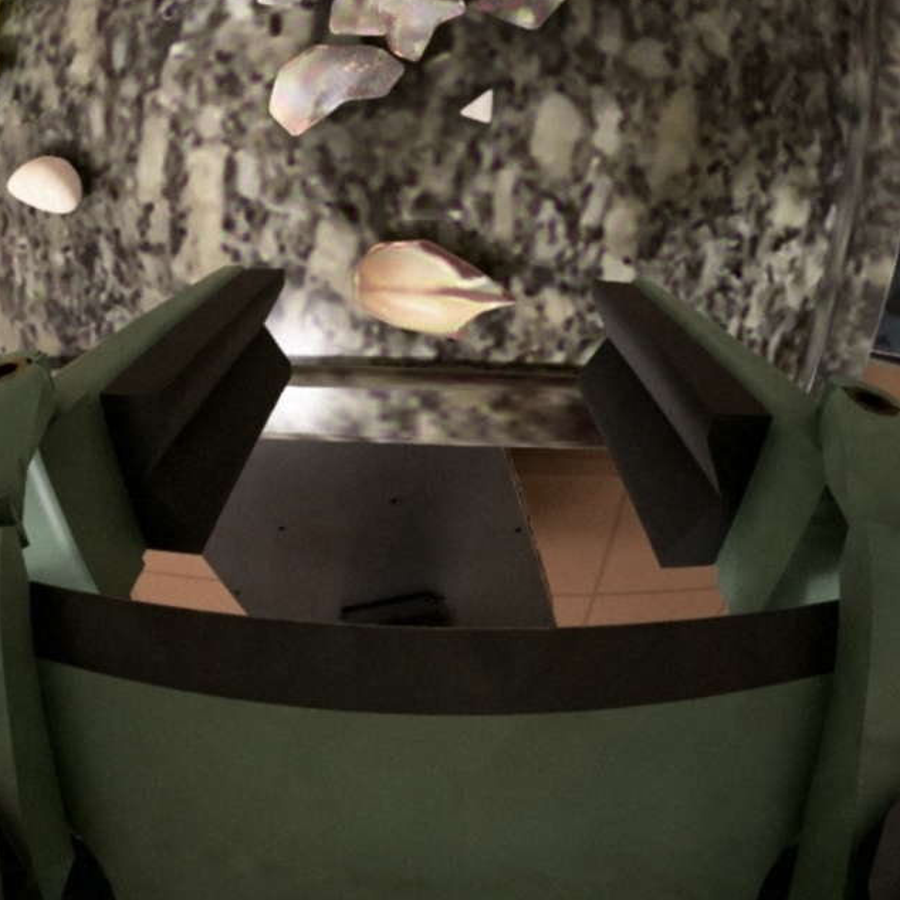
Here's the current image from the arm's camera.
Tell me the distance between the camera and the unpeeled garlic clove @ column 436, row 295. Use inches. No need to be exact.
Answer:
5
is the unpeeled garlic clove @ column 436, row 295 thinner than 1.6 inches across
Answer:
Yep
